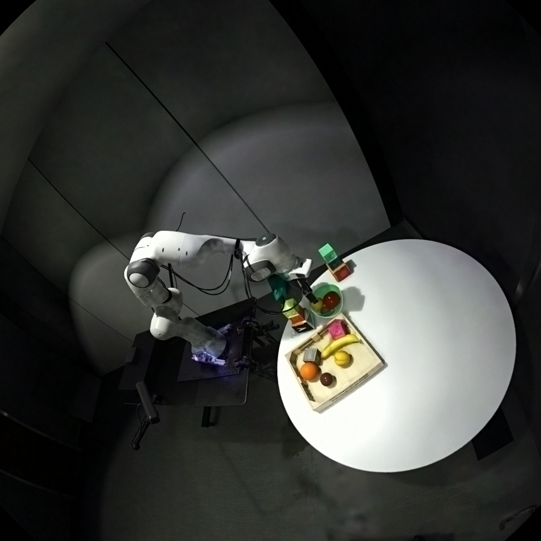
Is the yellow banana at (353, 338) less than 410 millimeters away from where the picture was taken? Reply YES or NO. NO
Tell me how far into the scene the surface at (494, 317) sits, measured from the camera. 612 millimeters
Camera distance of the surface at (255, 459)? 1448 millimeters
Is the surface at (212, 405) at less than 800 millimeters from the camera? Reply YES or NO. NO
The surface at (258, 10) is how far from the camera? 923 millimeters
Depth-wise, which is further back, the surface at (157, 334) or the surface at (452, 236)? the surface at (452, 236)
